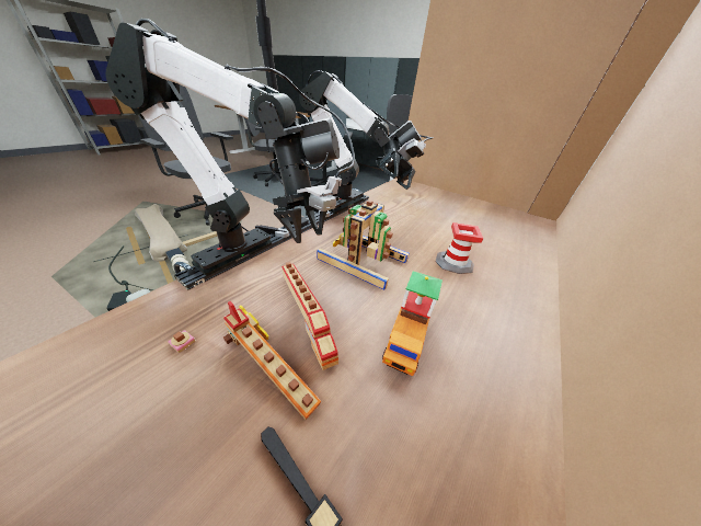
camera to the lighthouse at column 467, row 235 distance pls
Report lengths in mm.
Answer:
636mm
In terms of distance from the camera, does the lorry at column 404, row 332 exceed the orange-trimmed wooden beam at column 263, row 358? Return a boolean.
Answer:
True
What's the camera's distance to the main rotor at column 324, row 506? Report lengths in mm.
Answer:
281mm
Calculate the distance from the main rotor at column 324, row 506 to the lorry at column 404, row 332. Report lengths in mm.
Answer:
279mm
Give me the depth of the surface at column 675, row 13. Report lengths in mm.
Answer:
669mm
